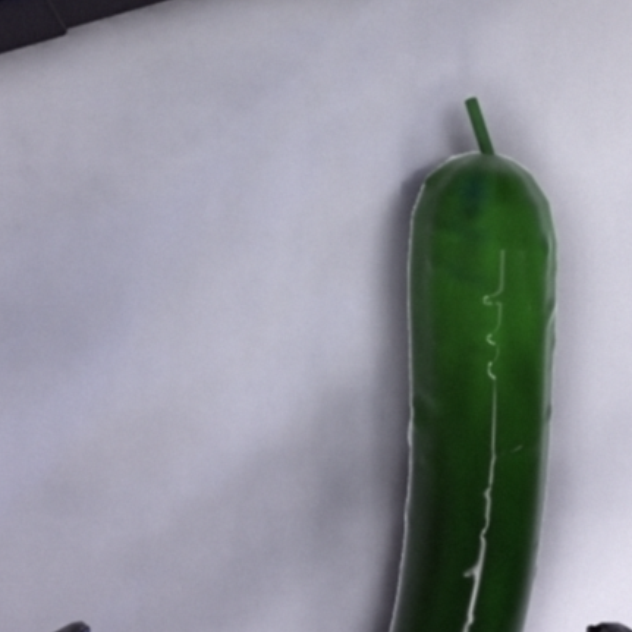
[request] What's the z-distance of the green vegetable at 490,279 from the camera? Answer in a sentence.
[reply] The green vegetable at 490,279 lies at roughly 17.8 centimetres from the camera.
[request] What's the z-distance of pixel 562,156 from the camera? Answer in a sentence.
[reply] Pixel 562,156 lies at roughly 21.5 centimetres from the camera.
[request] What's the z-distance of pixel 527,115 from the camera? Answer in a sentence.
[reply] Pixel 527,115 lies at roughly 21.7 centimetres from the camera.
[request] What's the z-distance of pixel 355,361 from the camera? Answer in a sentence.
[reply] Pixel 355,361 lies at roughly 20.6 centimetres from the camera.
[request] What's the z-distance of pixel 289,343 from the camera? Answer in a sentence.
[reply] Pixel 289,343 lies at roughly 20.7 centimetres from the camera.
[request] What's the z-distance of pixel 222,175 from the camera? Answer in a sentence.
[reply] Pixel 222,175 lies at roughly 21.4 centimetres from the camera.
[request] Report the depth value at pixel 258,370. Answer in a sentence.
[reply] By my estimate, pixel 258,370 is 20.6 centimetres from the camera.
